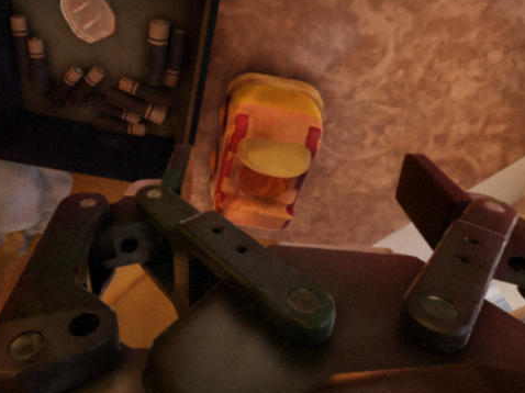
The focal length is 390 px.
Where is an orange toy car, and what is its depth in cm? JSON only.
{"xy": [250, 142], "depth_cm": 28.6}
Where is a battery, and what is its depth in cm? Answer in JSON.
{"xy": [74, 93], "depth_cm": 31.9}
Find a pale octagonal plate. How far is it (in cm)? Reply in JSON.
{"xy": [87, 11], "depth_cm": 29.1}
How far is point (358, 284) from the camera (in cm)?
8.6
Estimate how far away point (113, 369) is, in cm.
7.4
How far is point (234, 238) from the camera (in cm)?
9.0
